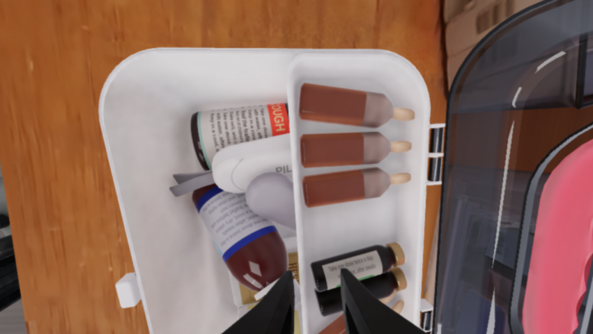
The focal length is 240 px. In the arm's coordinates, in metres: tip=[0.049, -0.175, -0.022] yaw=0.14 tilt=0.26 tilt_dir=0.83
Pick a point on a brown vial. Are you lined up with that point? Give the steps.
Brown vial: at (323, 151)
Spot straight below the gripper: (304, 250)
Offset right in the image ~ 0.011 m
Offset up in the image ~ 0.059 m
Image right, in the arm's axes = (cos(yaw), sin(yaw)) = (cos(0.14), sin(0.14)) = (0.990, 0.140)
Image up, in the arm's axes = (-sin(yaw), cos(yaw)) = (-0.140, 0.990)
Move = offset right * image right + offset up * image up = 0.011 * (0.990, 0.140) + 0.059 * (-0.140, 0.990) = (0.003, 0.060) m
Target = tip + move = (0.049, -0.175) + (0.003, 0.060) = (0.052, -0.115) m
Distance to move = sqrt(0.003**2 + 0.060**2) = 0.060 m
Lined up (within 0.02 m)? 0.060 >= 0.02, so no
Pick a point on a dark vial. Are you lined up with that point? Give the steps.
Dark vial: at (392, 254)
Spot straight below the gripper: (304, 250)
Offset right in the image ~ 0.051 m
Offset up in the image ~ -0.005 m
Image right, in the arm's axes = (cos(yaw), sin(yaw)) = (cos(0.14), sin(0.14)) = (0.990, 0.140)
Image up, in the arm's axes = (-sin(yaw), cos(yaw)) = (-0.140, 0.990)
Move = offset right * image right + offset up * image up = 0.051 * (0.990, 0.140) + (-0.005) * (-0.140, 0.990) = (0.051, 0.002) m
Target = tip + move = (0.049, -0.175) + (0.051, 0.002) = (0.100, -0.173) m
Distance to move = sqrt(0.051**2 + 0.002**2) = 0.051 m
Lined up (within 0.02 m)? 0.051 >= 0.02, so no
